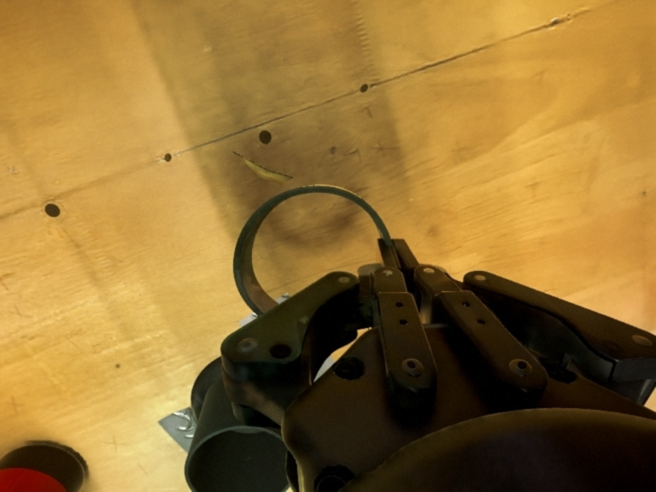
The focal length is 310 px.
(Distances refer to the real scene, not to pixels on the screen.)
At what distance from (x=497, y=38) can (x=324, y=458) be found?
27.7cm

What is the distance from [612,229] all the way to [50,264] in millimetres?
462

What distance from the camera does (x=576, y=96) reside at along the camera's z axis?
241 millimetres

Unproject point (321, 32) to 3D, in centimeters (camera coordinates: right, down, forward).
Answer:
(-0.4, -14.3, 20.9)

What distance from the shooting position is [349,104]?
0.736 feet

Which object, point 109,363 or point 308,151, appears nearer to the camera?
point 308,151

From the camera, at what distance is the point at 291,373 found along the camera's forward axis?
0.273ft

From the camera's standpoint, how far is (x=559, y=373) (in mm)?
83

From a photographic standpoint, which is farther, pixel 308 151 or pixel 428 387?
pixel 308 151

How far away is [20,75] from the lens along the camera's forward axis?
19.7cm

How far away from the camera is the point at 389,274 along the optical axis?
12.5cm

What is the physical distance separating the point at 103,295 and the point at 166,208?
0.287ft

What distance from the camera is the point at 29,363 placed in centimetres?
25.3

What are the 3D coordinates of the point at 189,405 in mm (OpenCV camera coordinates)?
(-125, 143, 282)

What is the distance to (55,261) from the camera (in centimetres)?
23.2

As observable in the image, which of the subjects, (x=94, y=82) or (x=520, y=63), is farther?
(x=520, y=63)

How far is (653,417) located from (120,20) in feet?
0.974
